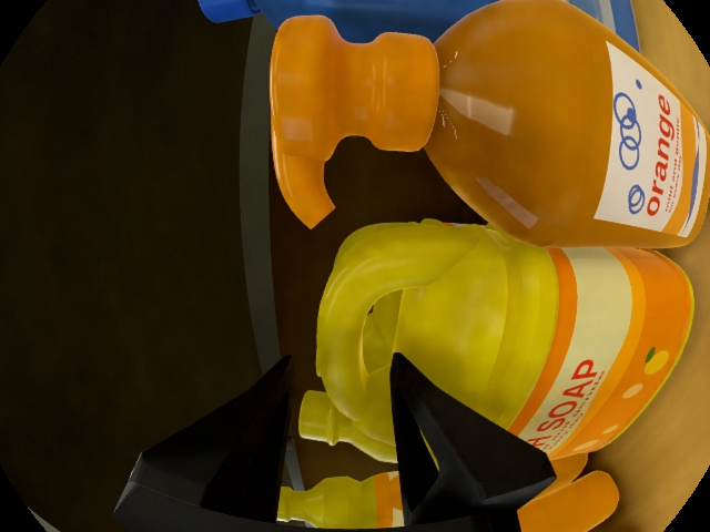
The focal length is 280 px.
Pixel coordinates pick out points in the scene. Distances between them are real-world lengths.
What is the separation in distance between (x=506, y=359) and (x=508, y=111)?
73 mm

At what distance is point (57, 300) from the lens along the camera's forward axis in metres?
0.07

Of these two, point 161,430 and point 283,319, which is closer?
point 161,430

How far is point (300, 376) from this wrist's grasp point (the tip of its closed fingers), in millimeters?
482

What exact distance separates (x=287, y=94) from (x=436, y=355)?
0.09 metres

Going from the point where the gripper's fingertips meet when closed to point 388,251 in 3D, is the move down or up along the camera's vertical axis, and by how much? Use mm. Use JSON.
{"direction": "up", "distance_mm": 46}

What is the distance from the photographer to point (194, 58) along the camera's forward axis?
5.91 inches

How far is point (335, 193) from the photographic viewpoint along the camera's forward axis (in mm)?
422

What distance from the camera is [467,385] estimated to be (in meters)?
0.08

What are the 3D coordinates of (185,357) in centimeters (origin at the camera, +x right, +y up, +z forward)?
(-13.4, -7.3, 18.7)

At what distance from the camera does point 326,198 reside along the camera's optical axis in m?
0.08

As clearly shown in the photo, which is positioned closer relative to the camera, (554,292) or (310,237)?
(554,292)

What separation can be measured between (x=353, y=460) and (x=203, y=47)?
89.9 centimetres

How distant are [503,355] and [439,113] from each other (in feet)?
0.24

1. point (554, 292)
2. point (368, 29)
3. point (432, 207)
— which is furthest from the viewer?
point (432, 207)

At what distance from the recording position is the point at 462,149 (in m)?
0.06

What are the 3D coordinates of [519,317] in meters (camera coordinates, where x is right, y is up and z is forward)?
(0.051, -0.016, 0.076)

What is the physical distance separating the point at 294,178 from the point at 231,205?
24.4 centimetres

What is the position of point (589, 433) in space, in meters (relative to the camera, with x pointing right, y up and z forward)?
(0.125, -0.090, 0.093)

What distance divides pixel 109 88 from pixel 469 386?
20.9cm

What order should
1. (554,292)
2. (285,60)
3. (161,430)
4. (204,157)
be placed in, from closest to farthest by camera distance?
(285,60)
(554,292)
(161,430)
(204,157)

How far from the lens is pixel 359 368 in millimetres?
121

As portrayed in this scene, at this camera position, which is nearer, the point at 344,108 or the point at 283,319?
the point at 344,108

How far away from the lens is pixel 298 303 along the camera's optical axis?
484 millimetres

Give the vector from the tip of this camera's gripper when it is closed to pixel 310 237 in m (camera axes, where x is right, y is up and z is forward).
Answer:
(-0.067, 0.087, 0.332)

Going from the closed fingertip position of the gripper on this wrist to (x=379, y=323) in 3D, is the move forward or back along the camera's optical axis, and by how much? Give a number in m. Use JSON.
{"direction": "forward", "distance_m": 0.099}

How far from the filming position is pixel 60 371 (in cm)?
6.7
